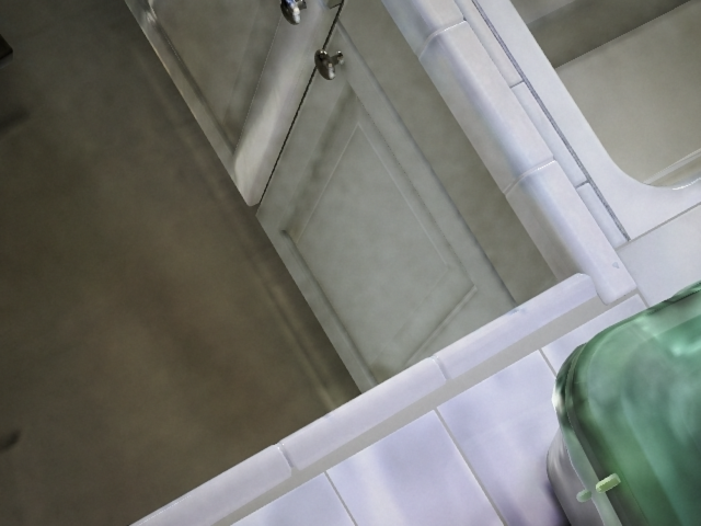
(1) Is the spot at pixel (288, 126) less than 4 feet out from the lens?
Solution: no
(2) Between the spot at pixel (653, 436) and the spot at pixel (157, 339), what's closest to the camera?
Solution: the spot at pixel (653, 436)
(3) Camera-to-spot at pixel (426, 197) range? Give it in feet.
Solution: 5.6 feet
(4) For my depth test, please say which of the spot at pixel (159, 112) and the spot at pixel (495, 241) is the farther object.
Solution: the spot at pixel (159, 112)
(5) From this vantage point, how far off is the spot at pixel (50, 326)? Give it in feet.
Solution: 7.4 feet
